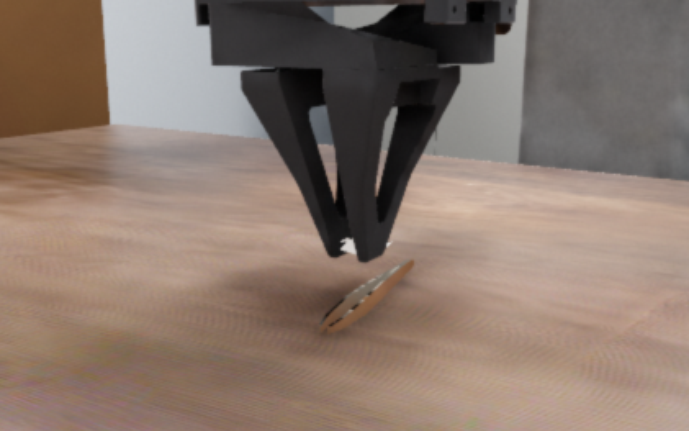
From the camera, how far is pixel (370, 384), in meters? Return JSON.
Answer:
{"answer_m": 0.228}
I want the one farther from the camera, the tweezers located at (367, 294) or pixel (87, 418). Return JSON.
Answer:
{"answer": "tweezers located at (367, 294)"}
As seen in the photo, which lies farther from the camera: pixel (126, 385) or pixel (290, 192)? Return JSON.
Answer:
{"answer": "pixel (290, 192)"}
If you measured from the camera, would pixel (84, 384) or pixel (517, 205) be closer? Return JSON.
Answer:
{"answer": "pixel (84, 384)"}
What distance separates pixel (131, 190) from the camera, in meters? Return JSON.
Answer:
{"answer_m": 0.498}
